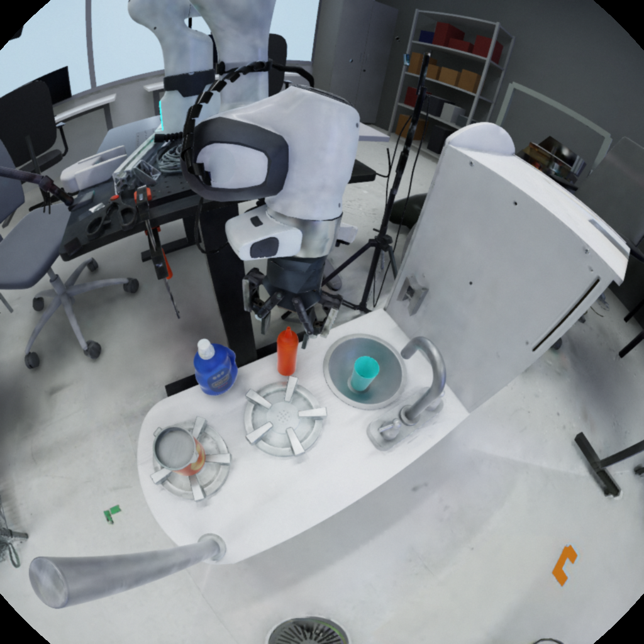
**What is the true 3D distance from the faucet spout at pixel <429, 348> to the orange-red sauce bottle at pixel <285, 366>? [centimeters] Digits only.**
24.1

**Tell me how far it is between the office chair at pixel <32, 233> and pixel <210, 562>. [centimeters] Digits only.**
120.5

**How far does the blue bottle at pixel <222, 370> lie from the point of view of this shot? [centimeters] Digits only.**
42.8

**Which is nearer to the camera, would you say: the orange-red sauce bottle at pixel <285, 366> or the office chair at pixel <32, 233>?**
orange-red sauce bottle

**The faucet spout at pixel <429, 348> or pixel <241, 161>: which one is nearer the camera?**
pixel <241, 161>

